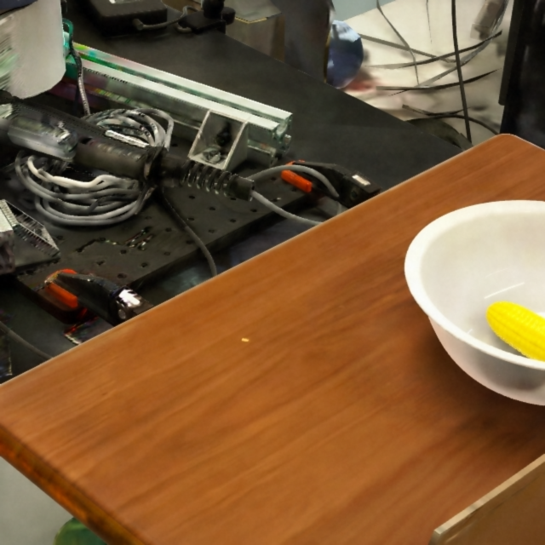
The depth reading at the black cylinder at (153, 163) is 1.250m.
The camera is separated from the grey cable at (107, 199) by 1.247m.
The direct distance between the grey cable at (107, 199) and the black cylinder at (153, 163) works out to 0.048m.
